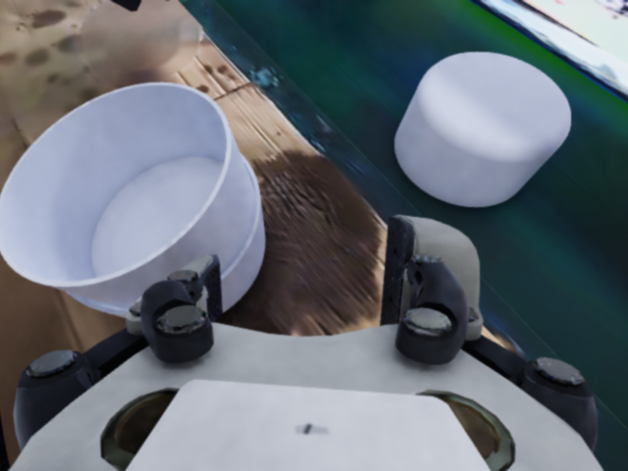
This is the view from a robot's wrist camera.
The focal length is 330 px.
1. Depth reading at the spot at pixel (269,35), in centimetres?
I'd estimate 50.0 cm.
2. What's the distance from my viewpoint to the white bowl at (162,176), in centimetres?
Looks like 30.4 cm.
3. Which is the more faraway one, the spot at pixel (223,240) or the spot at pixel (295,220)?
Looks like the spot at pixel (295,220).
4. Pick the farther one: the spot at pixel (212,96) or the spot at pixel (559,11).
It's the spot at pixel (559,11).
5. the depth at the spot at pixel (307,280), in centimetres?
Close to 31.6 cm.
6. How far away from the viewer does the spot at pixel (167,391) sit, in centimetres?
Approximately 4.7 cm.
